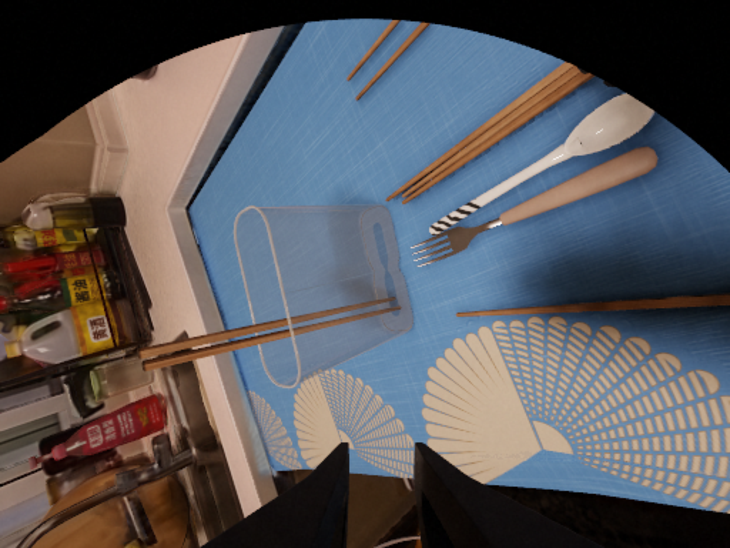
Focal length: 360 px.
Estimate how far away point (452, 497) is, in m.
0.07
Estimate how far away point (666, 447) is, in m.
0.23
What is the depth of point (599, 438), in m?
0.26
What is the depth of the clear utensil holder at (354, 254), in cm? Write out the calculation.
True span ≈ 13.3 cm
Opposite edges: (307, 205), (343, 362)
Span in pixels = √((343 - 307)² + (362 - 205)²) = 161 px
Depth = focal length · true span / span in pixels = 360 · 13.3 / 161 = 29.7 cm
